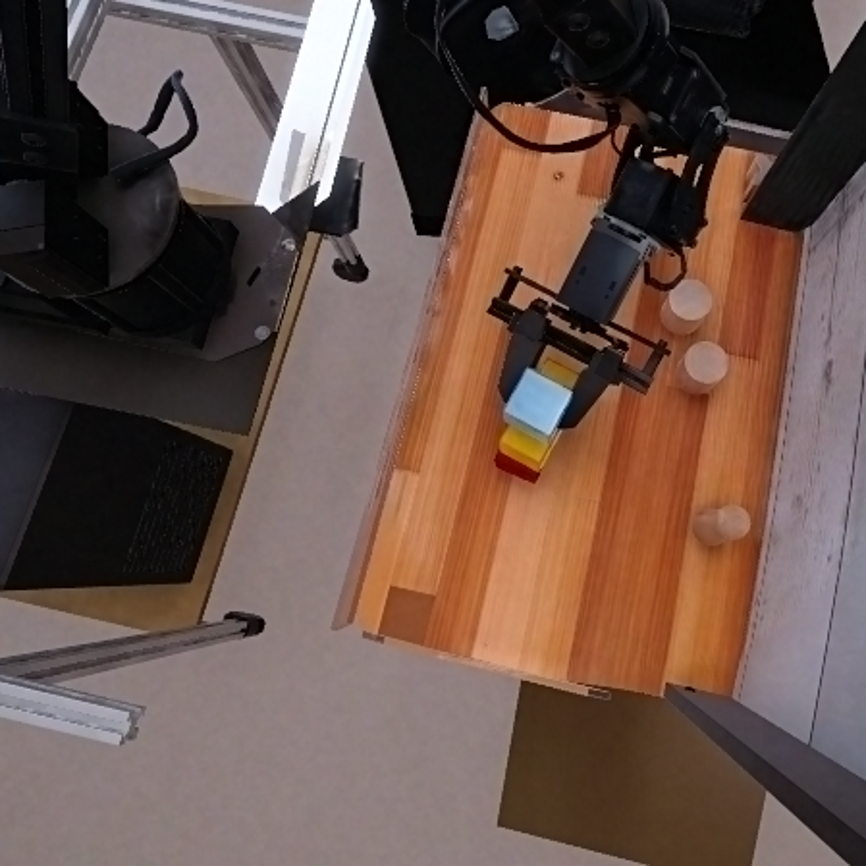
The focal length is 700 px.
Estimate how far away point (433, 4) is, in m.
0.597
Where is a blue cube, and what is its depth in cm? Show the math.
Pixel: (537, 402)
Edge pixels: (524, 431), (550, 378)
Apparent size = sqrt((550 - 524)**2 + (431 - 378)**2) = 59 px
True size ~ 3.4 cm
Depth = focal length * true size / apparent size = 700 * 3.4 / 59 = 40.3 cm
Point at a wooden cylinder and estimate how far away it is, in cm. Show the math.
Pixel: (706, 369)
Edge pixels: (680, 388), (721, 348)
Apparent size = sqrt((721 - 680)**2 + (388 - 348)**2) = 57 px
True size ~ 3.9 cm
Depth = focal length * true size / apparent size = 700 * 3.9 / 57 = 47.9 cm
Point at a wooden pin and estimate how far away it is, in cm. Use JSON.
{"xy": [720, 521], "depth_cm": 40.5}
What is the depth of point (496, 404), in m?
0.477
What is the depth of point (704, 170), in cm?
36.1
